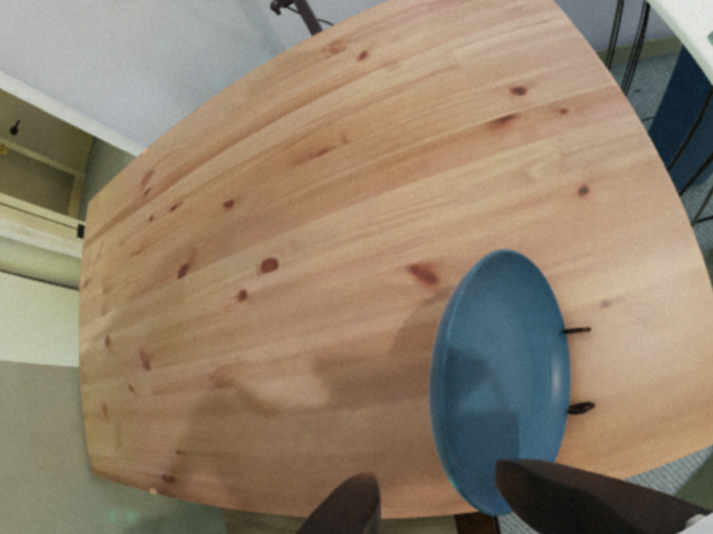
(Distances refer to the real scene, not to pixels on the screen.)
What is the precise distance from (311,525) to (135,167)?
0.898 m

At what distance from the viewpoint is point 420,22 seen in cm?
46.5

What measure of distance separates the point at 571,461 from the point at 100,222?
1052 millimetres

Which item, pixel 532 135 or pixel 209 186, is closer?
pixel 532 135

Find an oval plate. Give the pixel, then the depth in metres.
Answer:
(508,394), 0.257 metres

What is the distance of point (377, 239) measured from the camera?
0.418m

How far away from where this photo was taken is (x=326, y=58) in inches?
20.87

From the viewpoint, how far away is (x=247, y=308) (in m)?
0.484

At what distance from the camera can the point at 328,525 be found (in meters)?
0.074

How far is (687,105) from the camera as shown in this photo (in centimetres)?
46.8

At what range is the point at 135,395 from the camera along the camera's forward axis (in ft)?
1.889

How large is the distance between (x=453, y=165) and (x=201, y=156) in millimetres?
463

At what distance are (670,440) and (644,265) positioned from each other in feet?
0.592

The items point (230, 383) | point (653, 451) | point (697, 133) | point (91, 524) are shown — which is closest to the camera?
point (653, 451)

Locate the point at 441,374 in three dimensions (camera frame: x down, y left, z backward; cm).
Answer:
(5.5, -4.3, -17.8)

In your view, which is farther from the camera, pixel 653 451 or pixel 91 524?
pixel 91 524

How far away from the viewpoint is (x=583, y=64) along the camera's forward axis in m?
0.344

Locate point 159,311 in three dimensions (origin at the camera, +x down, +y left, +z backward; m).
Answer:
(0.078, 0.349, -0.578)
